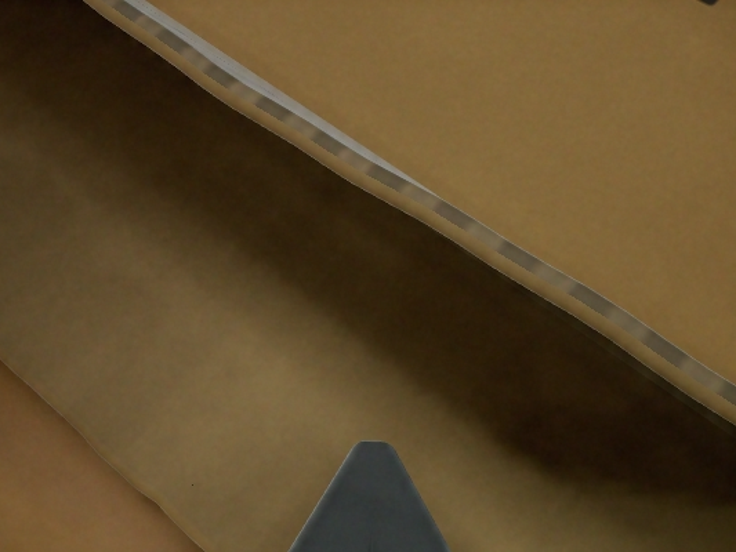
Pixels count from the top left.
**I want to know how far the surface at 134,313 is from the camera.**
That's 147 millimetres.

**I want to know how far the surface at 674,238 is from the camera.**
That's 147 millimetres.

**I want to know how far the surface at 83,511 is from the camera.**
That's 135 millimetres.

